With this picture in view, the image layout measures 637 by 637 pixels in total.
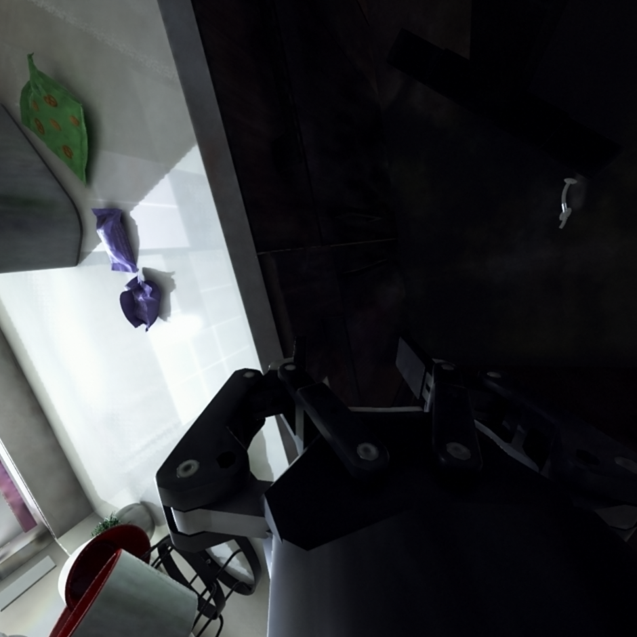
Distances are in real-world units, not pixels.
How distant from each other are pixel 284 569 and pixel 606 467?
0.091m

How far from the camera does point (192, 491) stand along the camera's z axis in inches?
2.50

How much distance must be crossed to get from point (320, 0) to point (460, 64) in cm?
44.4

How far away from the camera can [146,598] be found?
258 mm

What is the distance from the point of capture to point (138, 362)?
1.287 ft

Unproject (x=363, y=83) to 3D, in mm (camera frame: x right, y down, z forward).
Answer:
(110, -588, 661)

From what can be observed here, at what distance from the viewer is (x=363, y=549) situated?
0.039m

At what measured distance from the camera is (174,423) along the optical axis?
1.293 ft

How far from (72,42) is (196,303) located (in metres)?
0.284

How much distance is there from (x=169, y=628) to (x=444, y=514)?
41.0 centimetres

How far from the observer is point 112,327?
1.314 feet

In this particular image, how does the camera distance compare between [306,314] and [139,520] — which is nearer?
[306,314]

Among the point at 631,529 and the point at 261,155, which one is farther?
the point at 261,155

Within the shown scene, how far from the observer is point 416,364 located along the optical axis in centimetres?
14.0

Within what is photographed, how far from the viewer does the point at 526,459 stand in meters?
0.100

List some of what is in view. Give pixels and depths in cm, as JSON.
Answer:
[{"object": "black mug rack", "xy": [204, 562], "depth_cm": 35.8}, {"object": "purple sachet", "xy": [141, 308], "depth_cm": 31.2}]

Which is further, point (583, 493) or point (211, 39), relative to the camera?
point (211, 39)

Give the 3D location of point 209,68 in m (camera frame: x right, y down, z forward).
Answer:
(-0.105, -0.238, 0.249)
